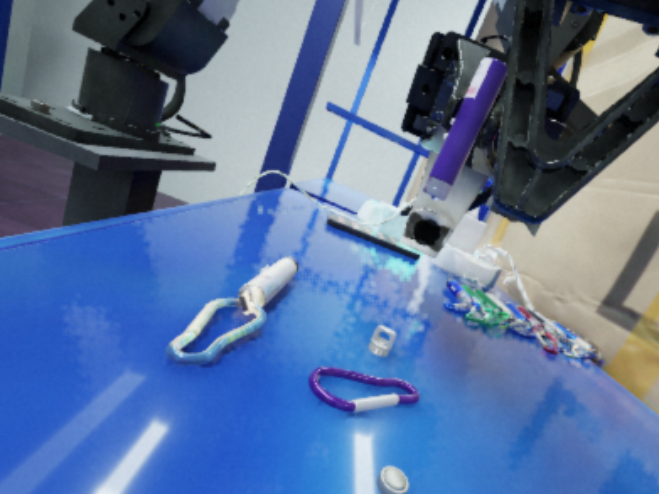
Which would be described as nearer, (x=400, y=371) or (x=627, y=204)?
(x=400, y=371)

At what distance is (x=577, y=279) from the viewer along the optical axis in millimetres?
356

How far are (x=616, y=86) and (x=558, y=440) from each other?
0.523m

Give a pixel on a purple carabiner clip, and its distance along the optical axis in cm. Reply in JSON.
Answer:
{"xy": [391, 383], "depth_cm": 13.1}

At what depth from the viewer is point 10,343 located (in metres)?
0.102

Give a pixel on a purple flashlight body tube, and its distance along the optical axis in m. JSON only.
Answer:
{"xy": [454, 161], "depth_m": 0.147}

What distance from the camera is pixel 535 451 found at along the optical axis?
119mm

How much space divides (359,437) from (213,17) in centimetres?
38.4

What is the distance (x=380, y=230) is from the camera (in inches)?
20.72

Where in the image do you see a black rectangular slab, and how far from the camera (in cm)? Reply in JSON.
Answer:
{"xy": [398, 247], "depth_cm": 45.0}

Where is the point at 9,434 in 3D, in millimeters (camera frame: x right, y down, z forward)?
(-61, 38, 78)

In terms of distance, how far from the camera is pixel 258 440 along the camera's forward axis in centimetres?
9.1

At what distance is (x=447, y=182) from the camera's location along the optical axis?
150mm

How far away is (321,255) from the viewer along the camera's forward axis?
0.965 ft

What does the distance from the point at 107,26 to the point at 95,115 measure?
74 millimetres

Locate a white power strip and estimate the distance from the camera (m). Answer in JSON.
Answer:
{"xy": [452, 258], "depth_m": 0.451}

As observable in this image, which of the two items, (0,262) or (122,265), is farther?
(122,265)

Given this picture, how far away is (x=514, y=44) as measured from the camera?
0.072 meters

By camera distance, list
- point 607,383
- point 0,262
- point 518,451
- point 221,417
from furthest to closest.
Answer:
point 607,383 > point 0,262 > point 518,451 > point 221,417

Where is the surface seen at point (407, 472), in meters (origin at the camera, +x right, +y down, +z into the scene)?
(0.025, 0.068, 0.092)

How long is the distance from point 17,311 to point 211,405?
0.206 ft

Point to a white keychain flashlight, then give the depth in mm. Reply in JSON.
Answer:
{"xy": [267, 282], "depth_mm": 164}
